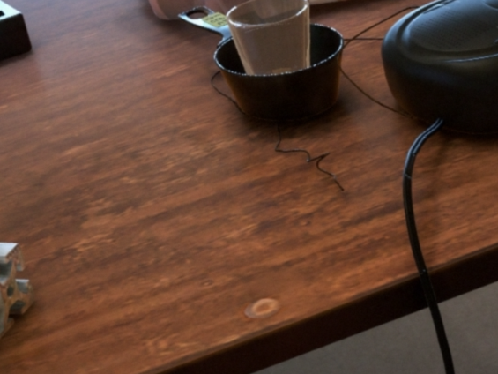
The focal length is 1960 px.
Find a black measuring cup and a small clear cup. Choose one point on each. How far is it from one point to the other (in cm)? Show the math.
Black measuring cup: at (268, 102), depth ≈ 123.1 cm
Small clear cup: at (259, 38), depth ≈ 122.9 cm
Gap across the image ≈ 4.1 cm
Depth gap = 123.1 − 122.9 = 0.2 cm
Total distance = √(gap across the image² + depth gap²) = √(4.1² + 0.2²) = 4.1 cm
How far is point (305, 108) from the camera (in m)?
1.229
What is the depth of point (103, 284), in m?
1.102
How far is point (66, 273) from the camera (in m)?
1.125
